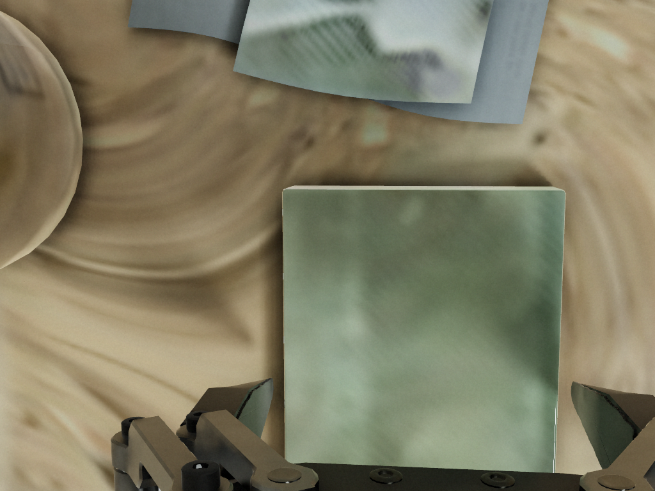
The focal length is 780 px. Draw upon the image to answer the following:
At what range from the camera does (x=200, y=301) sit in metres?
0.250

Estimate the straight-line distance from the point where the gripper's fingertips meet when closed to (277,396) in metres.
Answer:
0.048

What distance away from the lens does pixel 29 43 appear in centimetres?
22.1

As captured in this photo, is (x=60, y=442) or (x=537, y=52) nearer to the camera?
(x=537, y=52)

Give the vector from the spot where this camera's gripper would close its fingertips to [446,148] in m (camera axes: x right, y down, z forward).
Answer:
(0.008, -0.071, 0.000)

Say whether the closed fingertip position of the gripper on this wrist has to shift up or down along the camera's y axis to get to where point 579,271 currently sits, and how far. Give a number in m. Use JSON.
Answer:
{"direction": "up", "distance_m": 0.034}

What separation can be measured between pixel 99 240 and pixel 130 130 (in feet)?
0.122

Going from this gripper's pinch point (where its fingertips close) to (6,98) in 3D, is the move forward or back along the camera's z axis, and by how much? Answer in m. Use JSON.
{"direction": "back", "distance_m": 0.039}

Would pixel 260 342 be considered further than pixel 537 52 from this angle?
Yes

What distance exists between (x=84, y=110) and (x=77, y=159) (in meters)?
0.020

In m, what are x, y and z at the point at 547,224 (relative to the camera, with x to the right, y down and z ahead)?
(0.062, -0.006, 0.218)

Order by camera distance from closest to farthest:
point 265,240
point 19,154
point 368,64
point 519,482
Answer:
point 519,482, point 19,154, point 368,64, point 265,240

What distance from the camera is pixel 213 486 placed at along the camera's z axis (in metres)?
0.119

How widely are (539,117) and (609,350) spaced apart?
74 mm

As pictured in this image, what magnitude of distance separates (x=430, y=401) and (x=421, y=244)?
0.047 metres

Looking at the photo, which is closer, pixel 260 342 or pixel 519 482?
pixel 519 482

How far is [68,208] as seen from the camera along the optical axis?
252mm

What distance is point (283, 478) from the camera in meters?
0.123

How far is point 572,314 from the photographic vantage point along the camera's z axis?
23.7 cm

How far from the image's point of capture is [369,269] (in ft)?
0.739

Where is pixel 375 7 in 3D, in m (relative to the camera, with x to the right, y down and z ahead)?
(0.013, -0.067, 0.219)

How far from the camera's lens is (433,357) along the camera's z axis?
226 mm

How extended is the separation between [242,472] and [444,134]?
0.440 ft

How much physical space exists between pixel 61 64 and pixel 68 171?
0.039 meters

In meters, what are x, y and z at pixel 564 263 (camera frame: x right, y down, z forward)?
(0.072, 0.006, 0.235)

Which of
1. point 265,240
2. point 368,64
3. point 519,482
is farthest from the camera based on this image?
point 265,240

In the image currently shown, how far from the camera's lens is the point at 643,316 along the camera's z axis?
235mm
